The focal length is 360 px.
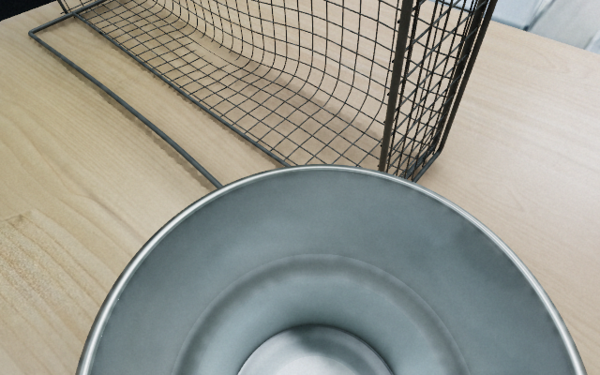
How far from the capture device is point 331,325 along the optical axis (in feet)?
0.452

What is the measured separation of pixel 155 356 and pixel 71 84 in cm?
28.9

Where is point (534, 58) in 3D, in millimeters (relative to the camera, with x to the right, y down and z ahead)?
(204, -112, 315)

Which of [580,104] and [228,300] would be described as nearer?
[228,300]

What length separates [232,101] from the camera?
278 mm

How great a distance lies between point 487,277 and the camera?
7.2 cm

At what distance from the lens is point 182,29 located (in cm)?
34.7

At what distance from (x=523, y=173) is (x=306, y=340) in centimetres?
18.3

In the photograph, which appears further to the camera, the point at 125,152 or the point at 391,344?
the point at 125,152

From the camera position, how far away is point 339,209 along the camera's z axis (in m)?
0.090

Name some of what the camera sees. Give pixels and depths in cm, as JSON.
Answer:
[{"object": "black wire mesh basket", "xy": [399, 46], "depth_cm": 10.5}]

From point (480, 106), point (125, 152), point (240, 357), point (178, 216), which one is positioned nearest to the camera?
point (178, 216)

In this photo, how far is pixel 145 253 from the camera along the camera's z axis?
0.067 metres

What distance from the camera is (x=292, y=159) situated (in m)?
0.240

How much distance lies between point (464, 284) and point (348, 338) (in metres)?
0.068

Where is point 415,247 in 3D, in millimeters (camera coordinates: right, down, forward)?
(28, 15, 88)

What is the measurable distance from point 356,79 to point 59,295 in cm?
24.8

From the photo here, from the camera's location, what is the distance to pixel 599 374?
159 mm
